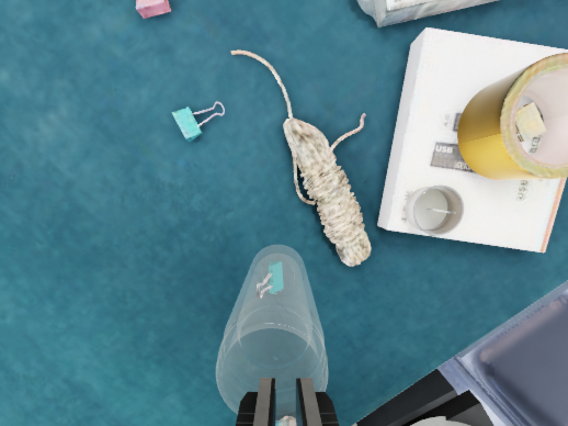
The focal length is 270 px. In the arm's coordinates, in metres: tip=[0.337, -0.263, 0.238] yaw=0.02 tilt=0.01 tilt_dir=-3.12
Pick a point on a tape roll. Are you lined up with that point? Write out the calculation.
Tape roll: pixel (485, 129)
Spot straight below the gripper: (284, 265)
Offset right in the picture: about 0.180 m
Offset up in the picture: about 0.143 m
Picture right, in the arm's axes = (cos(yaw), sin(yaw)) = (cos(0.02), sin(0.02)) = (1.000, 0.020)
Picture up, in the arm's axes = (-sin(yaw), cos(yaw)) = (-0.020, 1.000)
Move = offset right * picture right + offset up * picture up = 0.180 * (1.000, 0.020) + 0.143 * (-0.020, 1.000) = (0.177, 0.147) m
Target = tip + move = (0.337, -0.263) + (0.177, 0.147) = (0.514, -0.116) m
Length of the move = sqrt(0.177^2 + 0.147^2) = 0.230 m
Lined up (within 0.02 m)? 0.230 >= 0.02, so no
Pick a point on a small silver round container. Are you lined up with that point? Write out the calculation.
Small silver round container: pixel (433, 214)
Spot straight below the gripper: (284, 265)
Offset right in the picture: about 0.157 m
Offset up in the picture: about 0.063 m
Picture right, in the arm's axes = (cos(yaw), sin(yaw)) = (cos(0.02), sin(0.02)) = (1.000, 0.020)
Picture up, in the arm's axes = (-sin(yaw), cos(yaw)) = (-0.020, 1.000)
Move = offset right * picture right + offset up * picture up = 0.157 * (1.000, 0.020) + 0.063 * (-0.020, 1.000) = (0.156, 0.066) m
Target = tip + move = (0.337, -0.263) + (0.156, 0.066) = (0.493, -0.197) m
Length of the move = sqrt(0.156^2 + 0.066^2) = 0.169 m
Lined up (within 0.02 m)? 0.169 >= 0.02, so no
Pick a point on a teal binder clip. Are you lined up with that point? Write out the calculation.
Teal binder clip: pixel (192, 129)
Spot straight below the gripper: (284, 265)
Offset right in the picture: about -0.103 m
Offset up in the picture: about 0.157 m
Picture right, in the arm's axes = (cos(yaw), sin(yaw)) = (cos(0.02), sin(0.02)) = (1.000, 0.020)
Picture up, in the arm's axes = (-sin(yaw), cos(yaw)) = (-0.020, 1.000)
Move = offset right * picture right + offset up * picture up = -0.103 * (1.000, 0.020) + 0.157 * (-0.020, 1.000) = (-0.106, 0.155) m
Target = tip + move = (0.337, -0.263) + (-0.106, 0.155) = (0.231, -0.108) m
Length of the move = sqrt((-0.106)^2 + 0.155^2) = 0.188 m
Lined up (within 0.02 m)? 0.188 >= 0.02, so no
